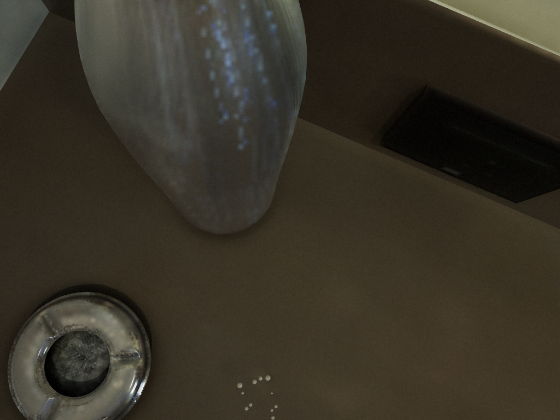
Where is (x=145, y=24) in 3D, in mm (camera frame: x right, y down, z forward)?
(-34, -47, 110)

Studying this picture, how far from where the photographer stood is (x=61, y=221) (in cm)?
35.4

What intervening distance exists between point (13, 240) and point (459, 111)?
1.141 feet

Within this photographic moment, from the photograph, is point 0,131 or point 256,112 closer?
point 256,112

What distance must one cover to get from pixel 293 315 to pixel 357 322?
0.176 ft

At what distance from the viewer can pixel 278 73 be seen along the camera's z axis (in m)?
0.142

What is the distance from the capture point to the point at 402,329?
35.9 cm

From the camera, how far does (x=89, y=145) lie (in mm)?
368

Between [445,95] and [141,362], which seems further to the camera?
[141,362]

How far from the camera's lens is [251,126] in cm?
15.2

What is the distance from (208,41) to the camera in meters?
0.116

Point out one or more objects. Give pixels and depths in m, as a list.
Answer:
- round metal ashtray [85, 310]: 0.316 m
- black wall socket [488, 149]: 0.293 m

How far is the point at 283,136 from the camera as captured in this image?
0.184 metres

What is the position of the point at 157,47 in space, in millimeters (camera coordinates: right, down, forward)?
(-33, -44, 116)

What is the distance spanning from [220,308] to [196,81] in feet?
0.835

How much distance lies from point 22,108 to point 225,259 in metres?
0.219

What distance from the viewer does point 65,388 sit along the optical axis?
0.327 meters

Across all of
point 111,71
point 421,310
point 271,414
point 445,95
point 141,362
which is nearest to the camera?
point 111,71
